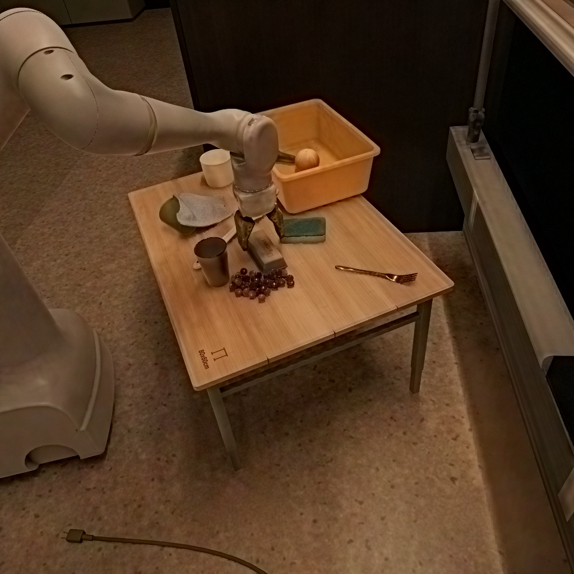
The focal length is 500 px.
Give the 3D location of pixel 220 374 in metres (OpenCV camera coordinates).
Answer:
(-0.129, 0.169, 0.966)

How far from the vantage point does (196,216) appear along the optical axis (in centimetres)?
130.4

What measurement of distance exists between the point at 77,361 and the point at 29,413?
0.567 feet

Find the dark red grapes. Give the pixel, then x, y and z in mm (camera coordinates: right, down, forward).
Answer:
(259, 279), at (-62, -16, 1118)

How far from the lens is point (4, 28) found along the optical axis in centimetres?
68.1

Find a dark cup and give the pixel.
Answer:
(212, 268)

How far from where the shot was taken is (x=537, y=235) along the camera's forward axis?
1158mm

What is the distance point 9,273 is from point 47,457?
1.730 ft

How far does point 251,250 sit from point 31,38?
0.64m

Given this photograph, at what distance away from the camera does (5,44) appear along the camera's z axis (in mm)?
680

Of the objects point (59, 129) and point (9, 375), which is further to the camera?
point (9, 375)

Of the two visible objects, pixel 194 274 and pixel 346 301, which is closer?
pixel 346 301

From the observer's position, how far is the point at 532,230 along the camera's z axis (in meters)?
1.17

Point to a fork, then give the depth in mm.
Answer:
(388, 276), 1113 mm

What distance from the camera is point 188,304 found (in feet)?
3.68

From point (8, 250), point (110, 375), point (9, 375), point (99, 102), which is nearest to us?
point (99, 102)

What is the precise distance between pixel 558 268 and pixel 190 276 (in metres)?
0.82

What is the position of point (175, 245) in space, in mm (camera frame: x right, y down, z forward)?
(-288, -108, 1292)

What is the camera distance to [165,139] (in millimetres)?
771

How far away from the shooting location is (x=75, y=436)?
1257 mm
